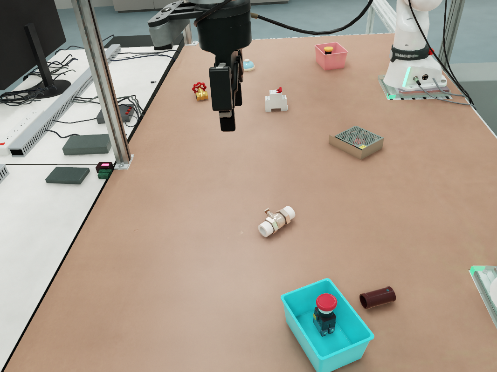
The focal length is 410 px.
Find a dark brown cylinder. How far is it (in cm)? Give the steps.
Pixel: (383, 292)
Edges: (360, 302), (394, 292)
Apparent span = √((394 - 360)² + (302 - 292)²) = 35 px
Physical span ≈ 7.0 cm
Distance = focal length · physical span / apparent span = 410 · 7.0 / 35 = 82.0 cm
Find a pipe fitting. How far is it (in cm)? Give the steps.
Pixel: (276, 224)
Edges: (258, 229), (290, 207)
Apparent span = √((290 - 258)² + (229 - 207)²) = 39 px
Physical span ≈ 10.2 cm
Distance = focal length · physical span / apparent span = 410 · 10.2 / 39 = 107.2 cm
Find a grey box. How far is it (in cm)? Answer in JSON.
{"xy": [79, 145], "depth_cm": 143.5}
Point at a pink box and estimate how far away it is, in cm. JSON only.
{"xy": [338, 57], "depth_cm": 178.8}
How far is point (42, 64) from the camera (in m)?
1.860
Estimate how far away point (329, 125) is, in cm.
143.7
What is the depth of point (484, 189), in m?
1.094
